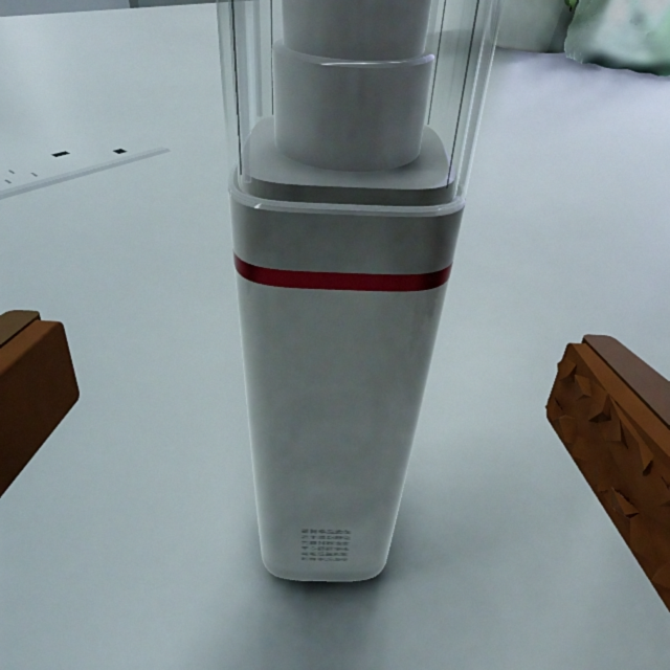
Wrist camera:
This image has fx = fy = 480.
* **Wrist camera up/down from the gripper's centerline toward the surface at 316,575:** down
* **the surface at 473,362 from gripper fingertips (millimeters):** 114
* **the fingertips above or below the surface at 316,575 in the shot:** above
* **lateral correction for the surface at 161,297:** left
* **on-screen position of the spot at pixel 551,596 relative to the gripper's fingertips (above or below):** below
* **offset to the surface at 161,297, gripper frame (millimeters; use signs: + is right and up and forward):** -64, -40, 118
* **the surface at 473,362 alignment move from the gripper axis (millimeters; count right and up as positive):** 51, -52
